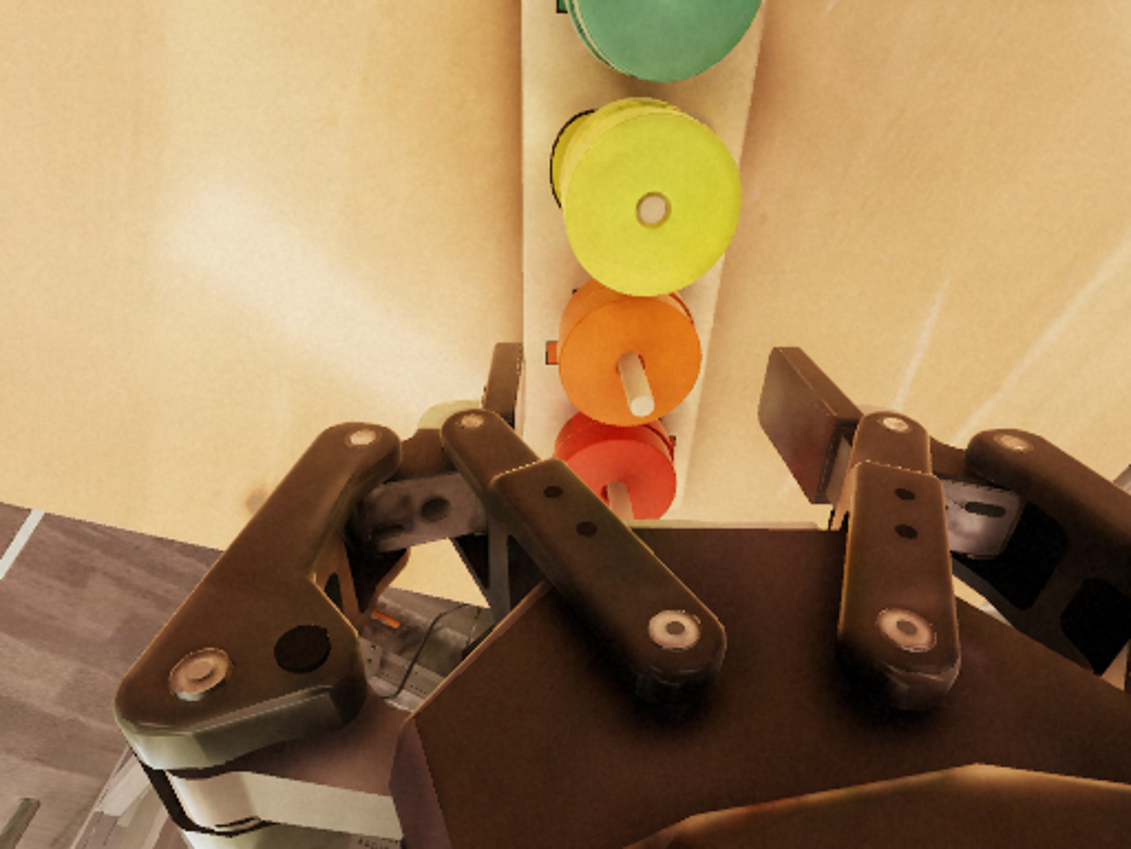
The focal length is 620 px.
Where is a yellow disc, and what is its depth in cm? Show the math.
Location: (619, 173)
Edge pixels: (652, 108), (652, 295)
Span in pixels = 295 - 108 = 187 px
Actual span: about 3.7 cm
Distance = focal length * actual span / span in pixels = 620 * 3.7 / 187 = 12.3 cm
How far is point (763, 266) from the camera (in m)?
0.18
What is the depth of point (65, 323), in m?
0.18
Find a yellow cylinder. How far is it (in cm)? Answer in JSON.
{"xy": [612, 107], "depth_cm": 13.7}
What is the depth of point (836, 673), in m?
0.07
